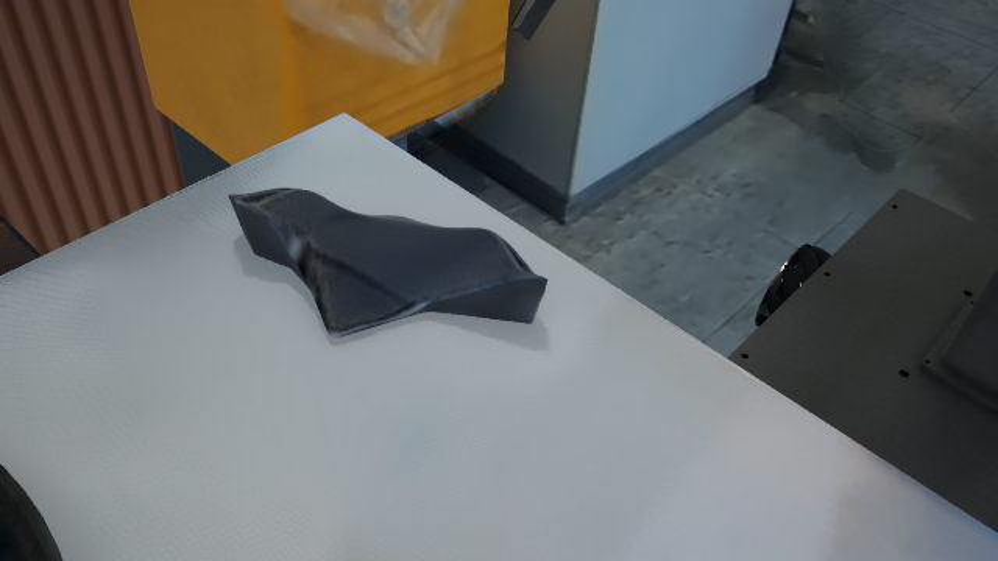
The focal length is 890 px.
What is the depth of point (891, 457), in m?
1.076
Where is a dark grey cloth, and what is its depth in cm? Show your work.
Position in the image: (429, 267)
Edges: (251, 249), (537, 311)
Apparent span = sqrt((537 - 251)^2 + (311 - 249)^2) = 293 px
Real span: about 16.9 cm
Depth = focal length * real span / apparent span = 890 * 16.9 / 293 = 51.3 cm
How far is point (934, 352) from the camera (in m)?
1.190
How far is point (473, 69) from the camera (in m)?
1.596
